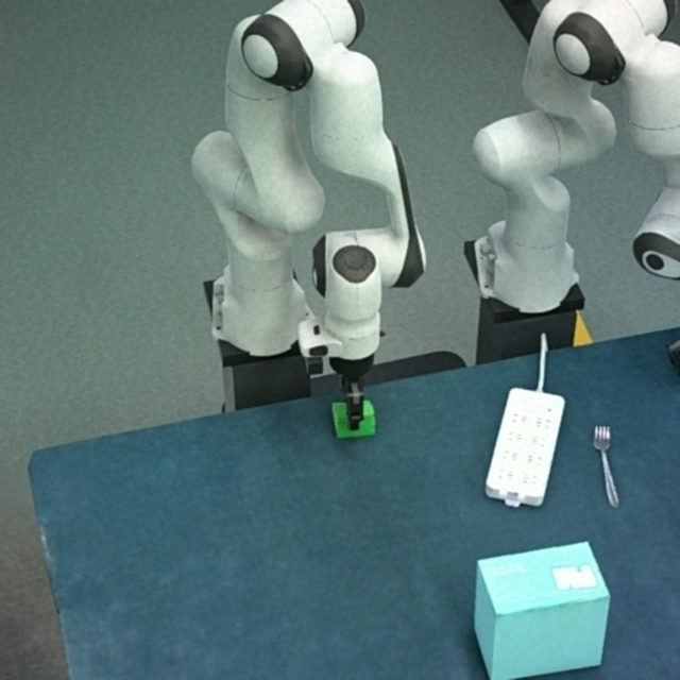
Estimate the camera's range to the white power strip located at (523, 460). Give it in metres. Just the number.
2.80
please estimate depth for pixel (534, 554)
Give it in metres. Just the number.
2.47
Tell me the distance from the camera to the turquoise product box located at (561, 591). Give it in metres. Just the number.
2.43
Can you tell how far the silver fork located at (613, 495) is from the camera, in metres? Just the number.
2.77
